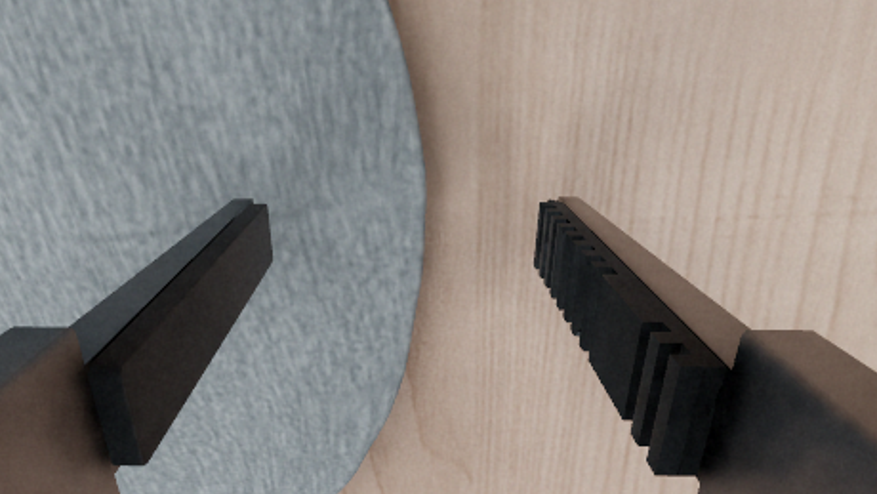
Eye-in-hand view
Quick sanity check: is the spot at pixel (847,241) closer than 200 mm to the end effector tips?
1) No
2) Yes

2

